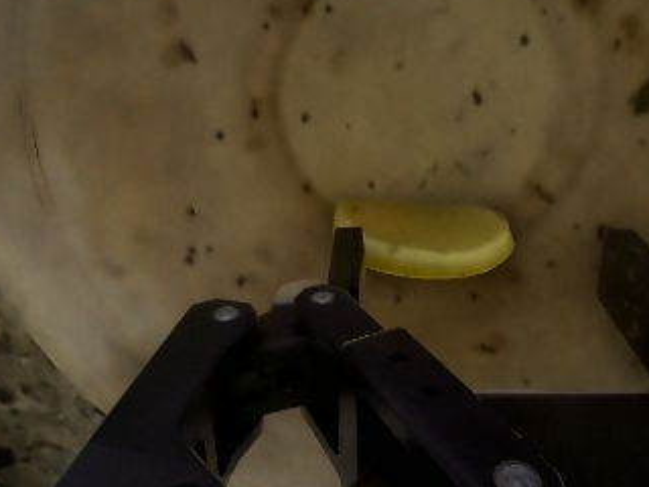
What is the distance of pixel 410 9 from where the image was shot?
158 millimetres

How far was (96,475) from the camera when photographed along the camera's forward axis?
80 mm

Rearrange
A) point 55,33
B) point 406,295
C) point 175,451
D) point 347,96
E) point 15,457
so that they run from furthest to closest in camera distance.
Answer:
point 15,457 > point 406,295 > point 347,96 > point 55,33 > point 175,451

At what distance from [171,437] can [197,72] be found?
111 millimetres

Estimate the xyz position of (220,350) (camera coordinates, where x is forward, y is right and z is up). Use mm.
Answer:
(105, -18, -18)

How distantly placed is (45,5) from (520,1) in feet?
0.39

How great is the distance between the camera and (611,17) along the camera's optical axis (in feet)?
0.51

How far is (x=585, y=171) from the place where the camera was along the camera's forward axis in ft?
0.58

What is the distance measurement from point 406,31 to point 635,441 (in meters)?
0.12

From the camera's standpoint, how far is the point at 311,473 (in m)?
0.16

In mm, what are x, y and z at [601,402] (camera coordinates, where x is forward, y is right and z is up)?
(92, 44, -25)

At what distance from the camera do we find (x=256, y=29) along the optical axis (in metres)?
0.17

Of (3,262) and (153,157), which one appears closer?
(3,262)

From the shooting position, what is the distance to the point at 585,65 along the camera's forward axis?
0.536 feet

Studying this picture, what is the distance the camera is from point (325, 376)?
0.394 ft

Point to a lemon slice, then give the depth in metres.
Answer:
(467, 242), 0.173 metres

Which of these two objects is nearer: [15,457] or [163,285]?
[163,285]

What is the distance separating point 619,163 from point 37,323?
0.534 ft
